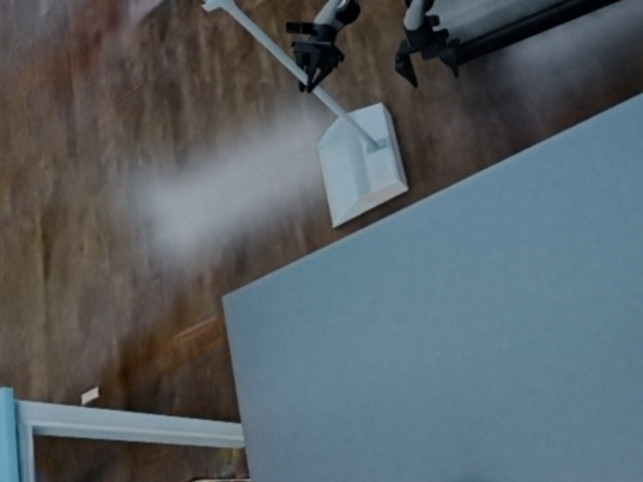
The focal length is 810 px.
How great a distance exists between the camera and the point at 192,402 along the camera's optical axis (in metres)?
2.30

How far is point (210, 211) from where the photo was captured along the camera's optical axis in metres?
2.44

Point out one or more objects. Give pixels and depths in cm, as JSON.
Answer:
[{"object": "white long-handled dustpan", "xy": [347, 169], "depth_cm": 216.8}]

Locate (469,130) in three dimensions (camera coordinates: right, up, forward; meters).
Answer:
(0.361, 0.268, 1.986)

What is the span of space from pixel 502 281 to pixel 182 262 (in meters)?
1.60

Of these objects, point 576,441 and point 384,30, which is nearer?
point 576,441

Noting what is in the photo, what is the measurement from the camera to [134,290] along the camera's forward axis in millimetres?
2557

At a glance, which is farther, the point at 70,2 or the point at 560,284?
the point at 70,2

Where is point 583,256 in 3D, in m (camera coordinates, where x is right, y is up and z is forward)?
(0.303, -0.018, 0.944)

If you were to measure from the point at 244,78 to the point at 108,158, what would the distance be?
2.044ft

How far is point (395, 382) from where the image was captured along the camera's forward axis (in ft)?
3.43

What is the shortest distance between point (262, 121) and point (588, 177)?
1549mm

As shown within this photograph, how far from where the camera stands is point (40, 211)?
9.719ft

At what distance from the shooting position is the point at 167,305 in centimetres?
245.5

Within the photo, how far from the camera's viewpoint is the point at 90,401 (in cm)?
255.3

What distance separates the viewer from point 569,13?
1.82 metres

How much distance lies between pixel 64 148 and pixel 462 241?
7.403 feet
